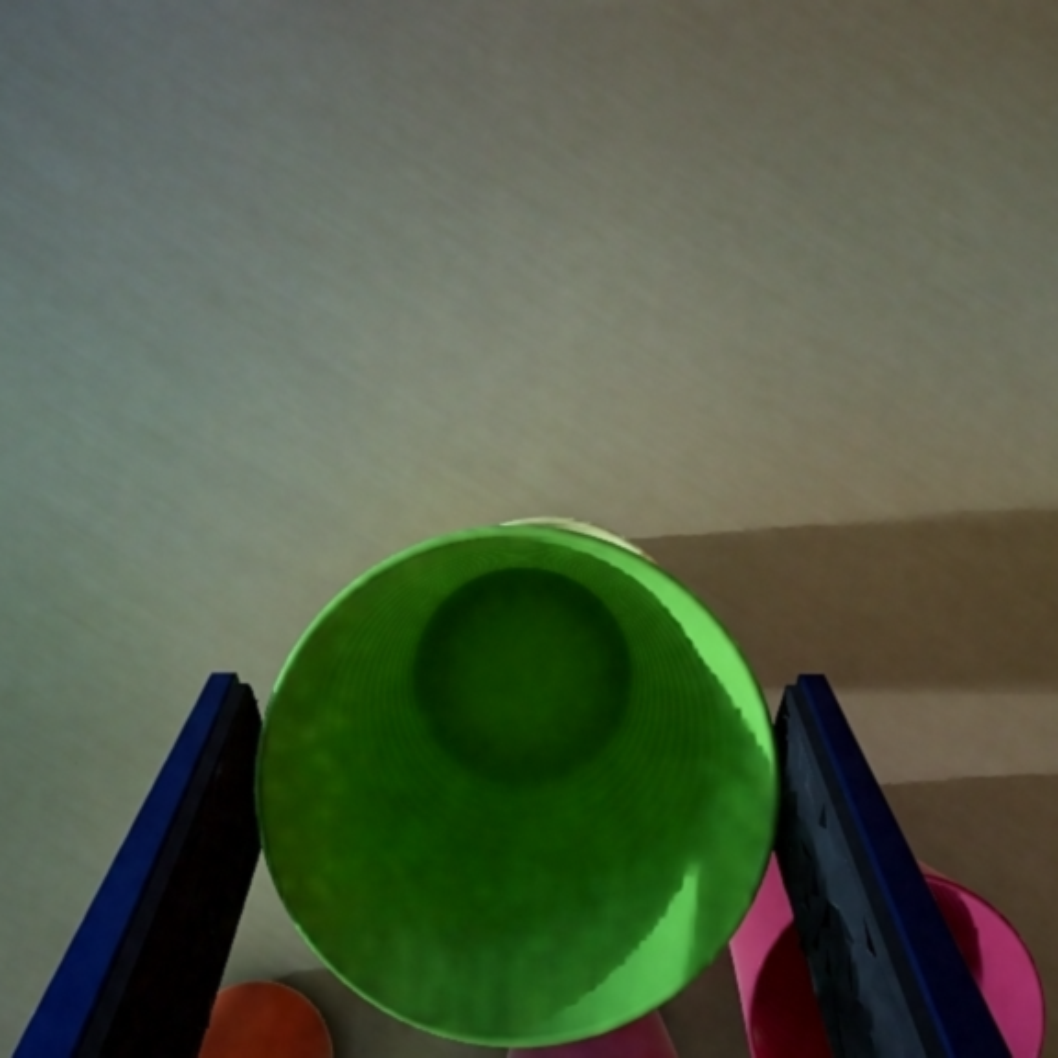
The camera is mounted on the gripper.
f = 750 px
The green plastic cup near 520,812 measures 3.1 in across.
The estimated depth of the green plastic cup near 520,812 from the camera is 6.7 in.
